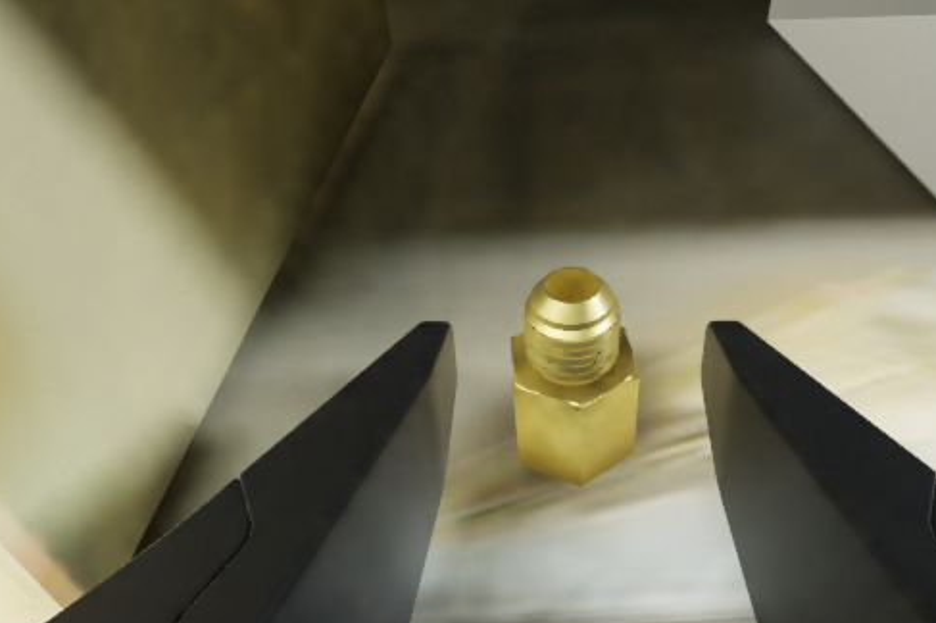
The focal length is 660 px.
Prompt: Looking at this picture, how long is the shiny gold hex adapter near column 589, row 397?
[a] 6 cm [b] 3 cm
Response: [b] 3 cm

Prompt: What's the camera depth reading for the shiny gold hex adapter near column 589, row 397?
[a] 18 cm [b] 9 cm
Response: [b] 9 cm

Prompt: Teleop here, how wide is the shiny gold hex adapter near column 589, row 397 so I can set the jaws?
[a] 2 cm [b] 3 cm
Response: [a] 2 cm

